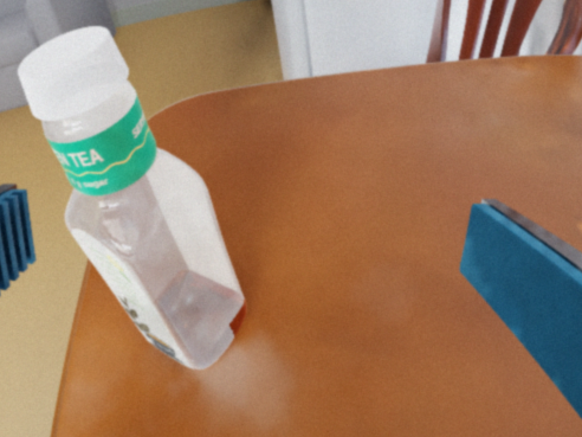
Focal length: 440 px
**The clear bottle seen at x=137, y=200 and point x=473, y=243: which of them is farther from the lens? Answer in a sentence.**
For the clear bottle seen at x=137, y=200 versus point x=473, y=243, the deeper object is the clear bottle seen at x=137, y=200.

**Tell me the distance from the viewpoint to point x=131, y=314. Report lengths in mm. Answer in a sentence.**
Measured from the camera, point x=131, y=314 is 249 mm away.

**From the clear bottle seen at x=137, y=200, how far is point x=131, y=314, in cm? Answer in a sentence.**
Point x=131, y=314 lies at a distance from the clear bottle seen at x=137, y=200 of about 10.3 cm.

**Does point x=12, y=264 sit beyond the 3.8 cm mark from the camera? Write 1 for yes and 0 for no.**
1

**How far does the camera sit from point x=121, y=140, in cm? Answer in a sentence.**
Measured from the camera, point x=121, y=140 is 15.8 cm away.

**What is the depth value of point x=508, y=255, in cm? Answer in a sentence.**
The z-distance from the camera to point x=508, y=255 is 7.3 cm.

